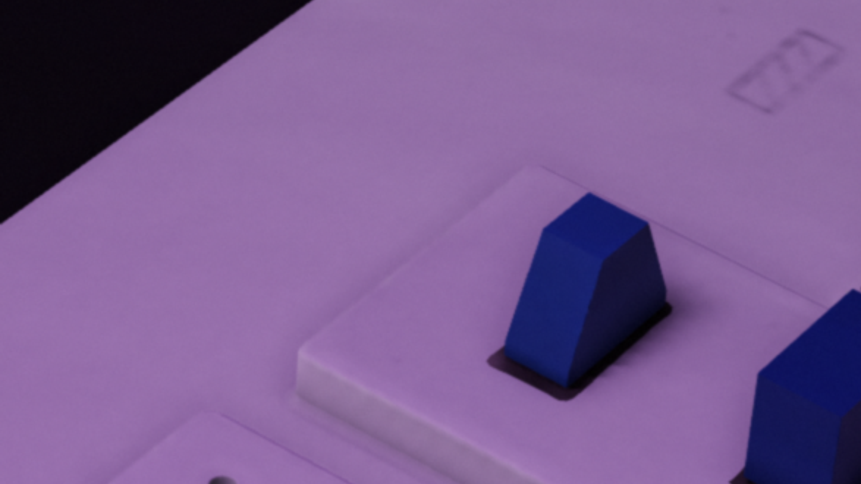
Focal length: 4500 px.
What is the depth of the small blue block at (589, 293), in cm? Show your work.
True span ≈ 2.2 cm
Opposite edges: (547, 377), (631, 214)
Apparent span = √((631 - 547)² + (377 - 214)²) = 183 px
Depth = focal length · true span / apparent span = 4500 · 2.2 / 183 = 54.1 cm
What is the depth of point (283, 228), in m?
0.58
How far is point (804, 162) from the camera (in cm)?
60.7
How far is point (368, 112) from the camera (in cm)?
60.5
